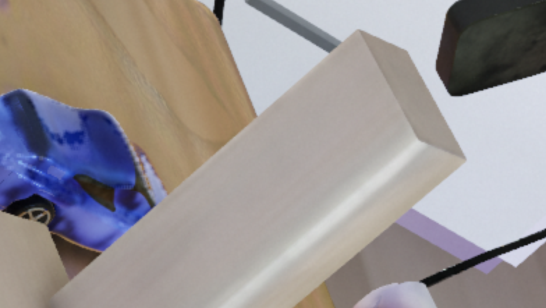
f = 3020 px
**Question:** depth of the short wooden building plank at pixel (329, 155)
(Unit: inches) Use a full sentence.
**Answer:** The distance between the lens and the short wooden building plank at pixel (329, 155) is 19.4 inches.

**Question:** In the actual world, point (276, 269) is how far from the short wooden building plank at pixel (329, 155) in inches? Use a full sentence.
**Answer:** The short wooden building plank at pixel (329, 155) lies at a distance from point (276, 269) of about 0.8 inches.

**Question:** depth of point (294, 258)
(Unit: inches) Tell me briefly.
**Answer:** The camera sees point (294, 258) at a depth of 19.5 inches.

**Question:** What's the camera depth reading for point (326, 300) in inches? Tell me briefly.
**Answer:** The camera sees point (326, 300) at a depth of 32.4 inches.

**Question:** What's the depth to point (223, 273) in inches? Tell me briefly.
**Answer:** Measured from the camera, point (223, 273) is 19.7 inches away.

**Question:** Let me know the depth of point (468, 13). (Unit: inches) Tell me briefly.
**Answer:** Point (468, 13) sits 21.0 inches from the camera.

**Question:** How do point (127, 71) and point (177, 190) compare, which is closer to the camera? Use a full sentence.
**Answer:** Comparing how far point (127, 71) and point (177, 190) are from the camera, the nearer is point (177, 190).

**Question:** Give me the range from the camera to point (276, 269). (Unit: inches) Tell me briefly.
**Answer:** Looking through the camera, point (276, 269) is about 19.6 inches away.

